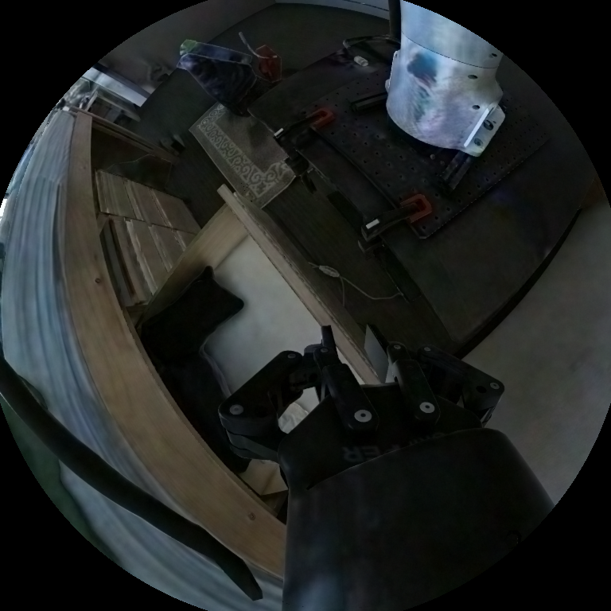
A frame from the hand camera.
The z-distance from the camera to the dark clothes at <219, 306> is 48.3 cm.
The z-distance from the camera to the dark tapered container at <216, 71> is 71.7 cm.
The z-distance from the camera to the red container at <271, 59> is 74.2 cm.
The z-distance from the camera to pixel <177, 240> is 82.0 cm.
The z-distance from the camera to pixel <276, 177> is 104.0 cm.
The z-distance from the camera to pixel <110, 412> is 19.7 cm.
